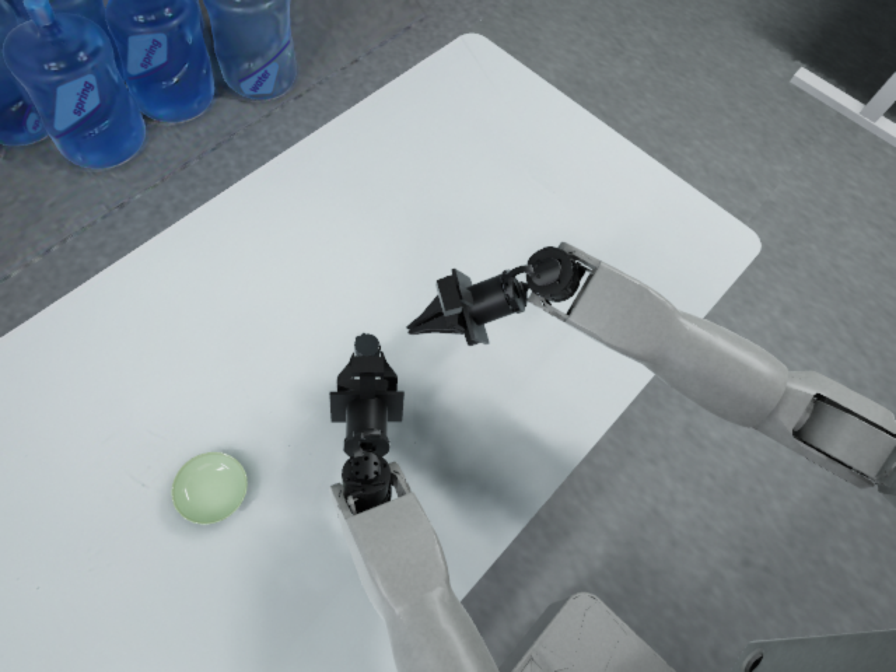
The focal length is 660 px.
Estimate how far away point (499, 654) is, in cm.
161.3
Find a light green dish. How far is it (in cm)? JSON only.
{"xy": [212, 473], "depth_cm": 94.1}
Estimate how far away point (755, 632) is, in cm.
170.4
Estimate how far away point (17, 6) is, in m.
1.931
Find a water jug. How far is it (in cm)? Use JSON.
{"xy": [94, 139], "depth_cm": 200.3}
